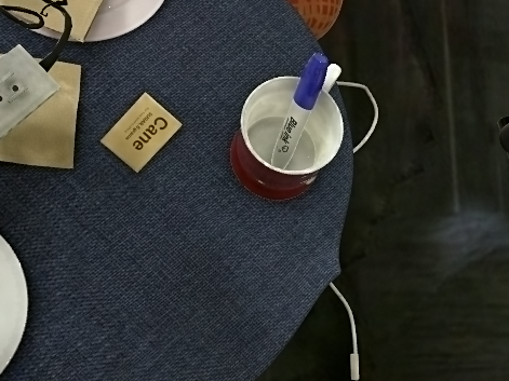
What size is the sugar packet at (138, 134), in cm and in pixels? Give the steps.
Real size ≈ 6.7 cm
Edge pixels: (118, 157), (164, 107)
Size in the image = √((164 − 118)² + (157 − 107)²) = 68 px
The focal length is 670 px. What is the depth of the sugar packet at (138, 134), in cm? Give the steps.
Depth = focal length × real size / size in the image = 670 × 6.7 / 68 = 66.0 cm
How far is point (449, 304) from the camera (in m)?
1.477
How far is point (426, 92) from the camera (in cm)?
156.2
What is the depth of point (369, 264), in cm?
144.7
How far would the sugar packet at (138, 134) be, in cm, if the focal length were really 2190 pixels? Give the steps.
Depth = focal length × real size / size in the image = 2190 × 6.7 / 68 = 215.8 cm
